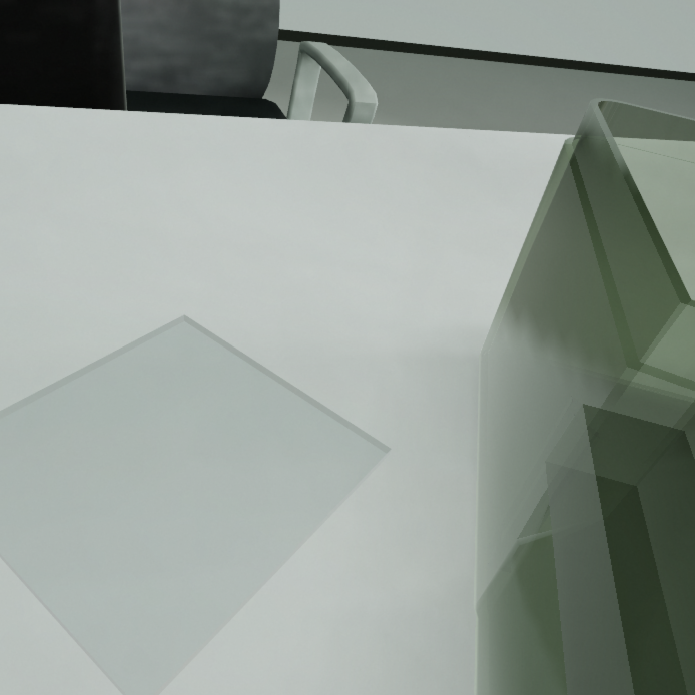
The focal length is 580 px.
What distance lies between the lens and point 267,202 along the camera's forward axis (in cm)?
15.7

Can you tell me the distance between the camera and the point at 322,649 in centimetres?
7.0

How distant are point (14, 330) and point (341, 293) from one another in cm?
6.5

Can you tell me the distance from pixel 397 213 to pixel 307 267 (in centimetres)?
4.2

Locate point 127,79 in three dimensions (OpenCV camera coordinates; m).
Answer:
(-0.385, -0.467, 1.026)

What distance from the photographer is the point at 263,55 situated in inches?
41.32

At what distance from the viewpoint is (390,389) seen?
11.0 cm

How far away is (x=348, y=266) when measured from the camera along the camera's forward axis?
0.140 meters

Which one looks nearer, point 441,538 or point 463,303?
point 441,538

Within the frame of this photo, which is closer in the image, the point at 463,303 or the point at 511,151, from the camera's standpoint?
the point at 463,303

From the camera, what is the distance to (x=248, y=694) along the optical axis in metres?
0.065

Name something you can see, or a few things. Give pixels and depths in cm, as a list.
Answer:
- short clear divider (177, 496): 8.0 cm

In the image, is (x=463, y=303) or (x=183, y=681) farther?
(x=463, y=303)

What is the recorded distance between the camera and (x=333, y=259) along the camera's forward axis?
0.463ft

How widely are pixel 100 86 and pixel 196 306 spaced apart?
21.8cm

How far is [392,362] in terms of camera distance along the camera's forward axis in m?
0.116

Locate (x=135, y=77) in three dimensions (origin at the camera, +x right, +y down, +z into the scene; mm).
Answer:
(-371, -471, 1028)

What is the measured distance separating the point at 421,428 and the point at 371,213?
0.079 m
